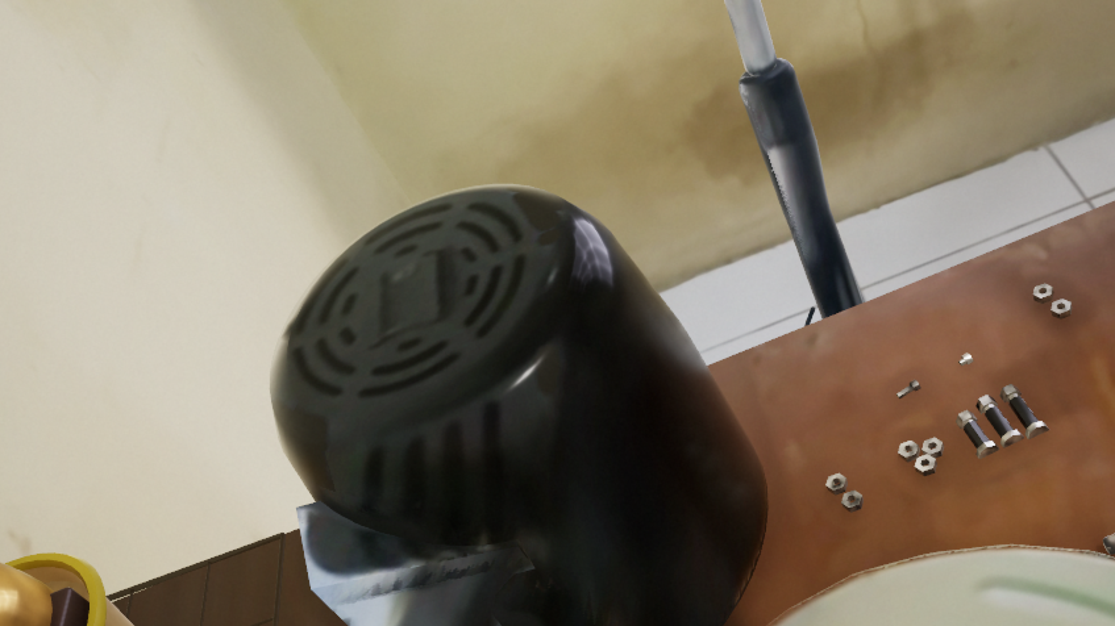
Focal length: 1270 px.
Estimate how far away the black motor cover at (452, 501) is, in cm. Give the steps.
True size: about 14.1 cm
Opposite edges: (322, 599), (684, 328)
Apparent size = sqrt((684 - 322)^2 + (599 - 328)^2) = 452 px
Depth = focal length * true size / apparent size = 1270 * 14.1 / 452 = 39.6 cm
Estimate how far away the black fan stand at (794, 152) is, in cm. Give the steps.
True size: about 4.0 cm
Opposite edges: (765, 162), (817, 145)
Apparent size = sqrt((817 - 765)^2 + (162 - 145)^2) = 55 px
Depth = focal length * true size / apparent size = 1270 * 4.0 / 55 = 92.4 cm
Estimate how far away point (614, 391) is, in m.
0.376
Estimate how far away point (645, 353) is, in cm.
39.0
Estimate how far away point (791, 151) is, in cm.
90.8
